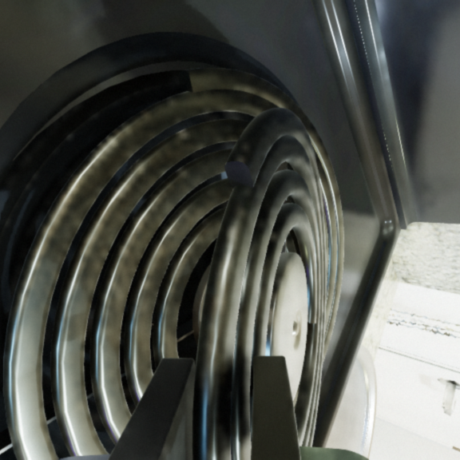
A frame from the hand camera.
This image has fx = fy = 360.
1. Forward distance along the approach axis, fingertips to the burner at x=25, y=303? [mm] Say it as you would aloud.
nine millimetres
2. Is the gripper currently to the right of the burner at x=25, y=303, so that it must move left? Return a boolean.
true
